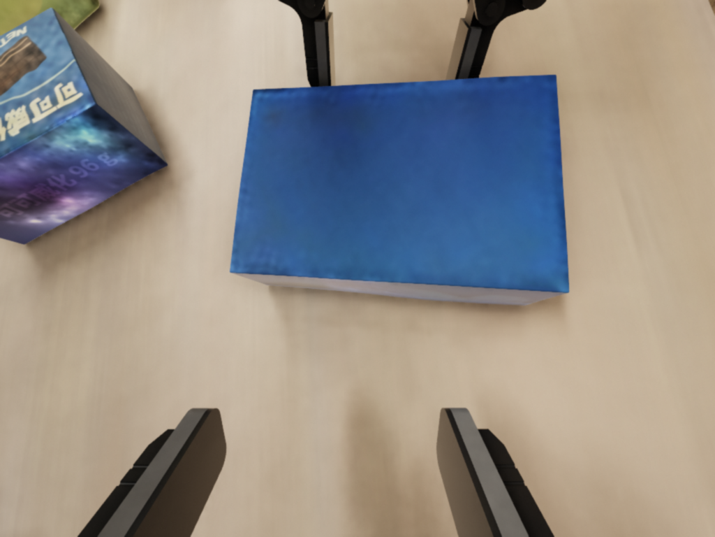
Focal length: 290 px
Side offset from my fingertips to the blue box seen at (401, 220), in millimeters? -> 29 mm to the right
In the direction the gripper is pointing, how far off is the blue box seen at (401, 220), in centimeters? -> ~6.7 cm
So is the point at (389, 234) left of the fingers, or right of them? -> Right
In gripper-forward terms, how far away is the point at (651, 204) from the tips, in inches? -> ~3.8 in
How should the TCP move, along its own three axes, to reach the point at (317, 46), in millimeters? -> 12 mm to the left, 136 mm up and 106 mm forward
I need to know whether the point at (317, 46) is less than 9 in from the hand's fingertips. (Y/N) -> Y
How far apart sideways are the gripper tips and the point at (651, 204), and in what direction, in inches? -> 6.8 in to the right
